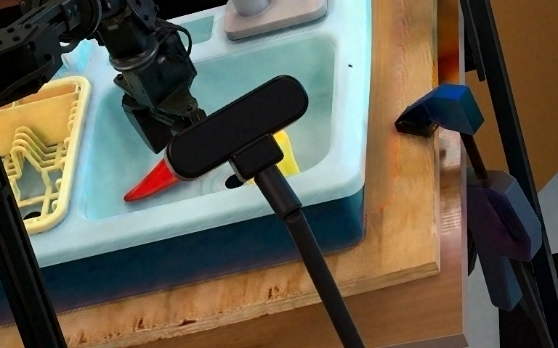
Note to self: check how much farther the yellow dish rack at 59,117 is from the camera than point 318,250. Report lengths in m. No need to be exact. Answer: 0.5
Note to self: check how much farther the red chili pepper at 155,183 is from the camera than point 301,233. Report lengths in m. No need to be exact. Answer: 0.5
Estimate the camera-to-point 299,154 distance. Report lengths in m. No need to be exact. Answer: 1.7
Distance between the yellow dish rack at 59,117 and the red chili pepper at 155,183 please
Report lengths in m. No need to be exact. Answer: 0.1
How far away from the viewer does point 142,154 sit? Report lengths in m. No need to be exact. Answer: 1.8
